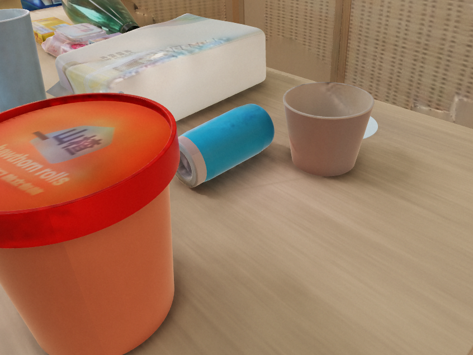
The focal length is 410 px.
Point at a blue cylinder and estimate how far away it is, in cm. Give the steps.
Location: (241, 128)
Edges: (209, 120), (233, 167)
Span in the image = √((233 − 209)² + (167 − 120)²) = 53 px
Real span ≈ 4.6 cm
Depth = focal length × real span ÷ span in the image = 410 × 4.6 ÷ 53 = 35.6 cm
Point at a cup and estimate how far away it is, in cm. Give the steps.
Location: (319, 141)
Edges: (287, 129), (366, 129)
Span in the image = 366 − 287 = 79 px
Real span ≈ 6.5 cm
Depth = focal length × real span ÷ span in the image = 410 × 6.5 ÷ 79 = 33.7 cm
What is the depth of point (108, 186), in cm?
16.9
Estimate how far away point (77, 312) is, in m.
0.193
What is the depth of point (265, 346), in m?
0.223
